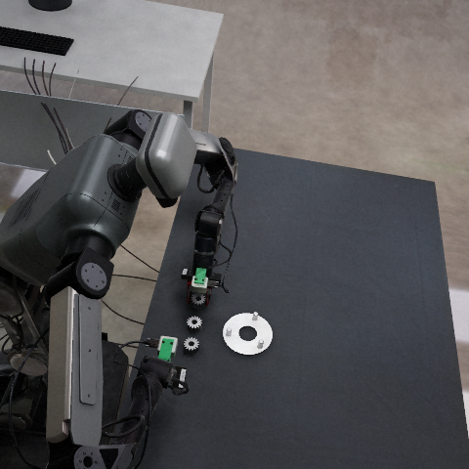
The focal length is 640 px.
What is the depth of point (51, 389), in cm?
116.6
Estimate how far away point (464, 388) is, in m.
2.84
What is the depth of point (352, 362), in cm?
177.7
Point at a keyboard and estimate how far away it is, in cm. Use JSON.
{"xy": [23, 40], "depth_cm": 281.6}
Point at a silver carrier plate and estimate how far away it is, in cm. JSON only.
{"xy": [255, 349], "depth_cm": 175.2}
